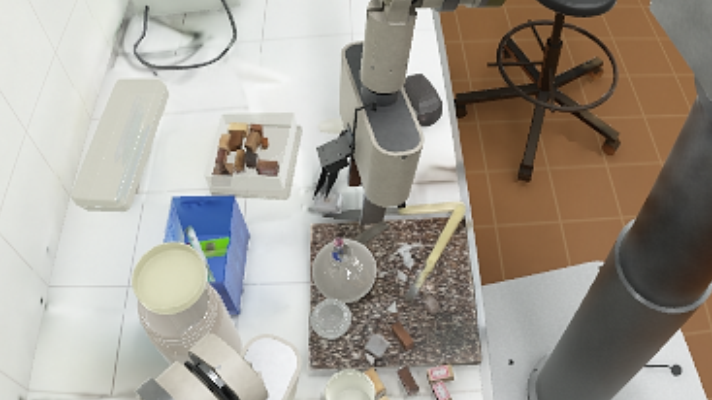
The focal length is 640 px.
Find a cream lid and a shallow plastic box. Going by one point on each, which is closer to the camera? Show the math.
Cream lid: at (179, 282), depth ≈ 67.6 cm
Shallow plastic box: at (280, 152), depth ≈ 95.5 cm
Depths: 67.6 < 95.5
Closer to the camera: cream lid
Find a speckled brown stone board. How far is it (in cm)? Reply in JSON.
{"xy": [433, 338], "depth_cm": 75.4}
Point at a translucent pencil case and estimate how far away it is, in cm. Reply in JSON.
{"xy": [113, 158], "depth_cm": 93.1}
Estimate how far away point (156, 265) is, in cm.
69.2
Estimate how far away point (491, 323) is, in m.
1.372
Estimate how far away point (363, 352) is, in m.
0.753
